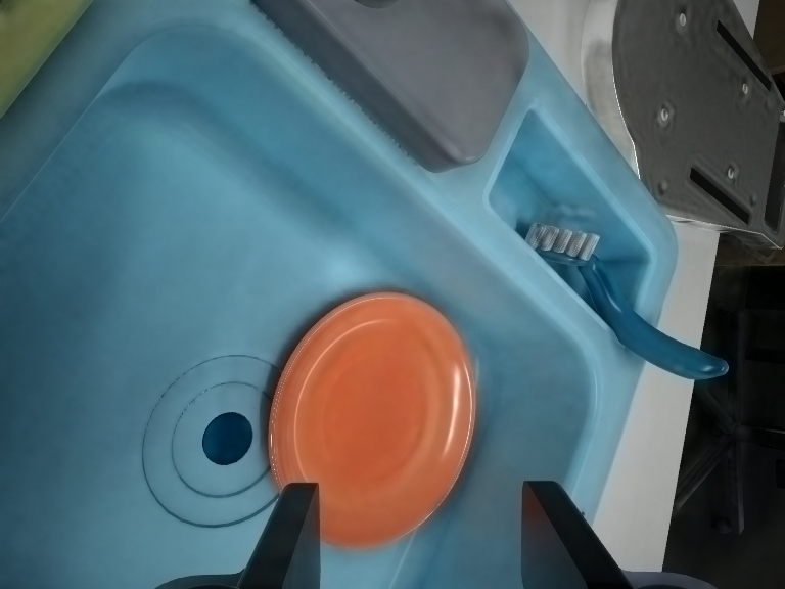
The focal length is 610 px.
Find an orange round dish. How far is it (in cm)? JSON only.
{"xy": [368, 358], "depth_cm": 23.7}
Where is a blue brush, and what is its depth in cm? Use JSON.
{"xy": [581, 242], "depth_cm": 23.3}
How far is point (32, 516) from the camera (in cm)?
17.2
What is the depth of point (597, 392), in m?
0.239
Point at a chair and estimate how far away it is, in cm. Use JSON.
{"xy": [724, 422], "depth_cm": 181.2}
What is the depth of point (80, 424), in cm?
17.9
